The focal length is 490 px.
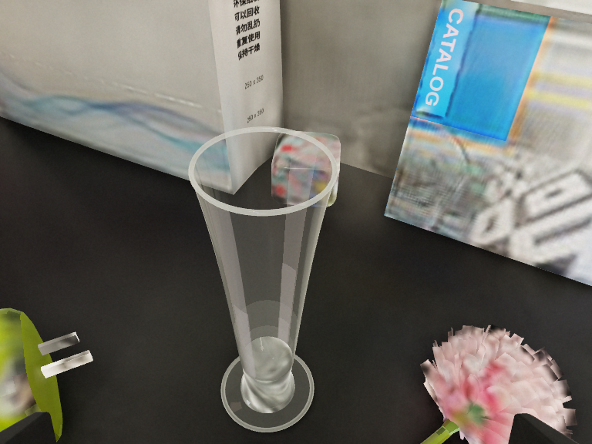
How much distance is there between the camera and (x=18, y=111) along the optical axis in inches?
16.50

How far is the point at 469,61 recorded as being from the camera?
0.296m

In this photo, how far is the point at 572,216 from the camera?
29.9cm

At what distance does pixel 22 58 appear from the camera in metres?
0.362

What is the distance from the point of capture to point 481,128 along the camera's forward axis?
305mm

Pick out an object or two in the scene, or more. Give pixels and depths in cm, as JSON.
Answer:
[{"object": "pink artificial flower", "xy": [479, 395], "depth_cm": 21.2}, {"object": "clear drinking glass", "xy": [247, 225], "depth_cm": 14.4}]

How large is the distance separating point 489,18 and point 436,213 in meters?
0.125

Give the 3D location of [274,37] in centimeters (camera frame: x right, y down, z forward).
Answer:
(-1.5, -12.9, 34.0)

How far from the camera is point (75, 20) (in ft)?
1.016

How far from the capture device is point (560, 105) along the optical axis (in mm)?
283

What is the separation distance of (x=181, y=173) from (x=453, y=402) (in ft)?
0.827

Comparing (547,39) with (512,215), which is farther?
(512,215)

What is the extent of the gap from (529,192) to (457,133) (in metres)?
0.058

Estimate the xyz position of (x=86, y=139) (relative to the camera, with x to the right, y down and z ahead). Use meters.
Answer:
(-0.173, -0.068, 0.401)

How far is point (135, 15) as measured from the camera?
287 millimetres

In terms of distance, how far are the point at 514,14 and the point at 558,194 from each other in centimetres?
11.0

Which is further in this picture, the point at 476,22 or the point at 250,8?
the point at 250,8

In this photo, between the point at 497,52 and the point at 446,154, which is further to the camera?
the point at 446,154
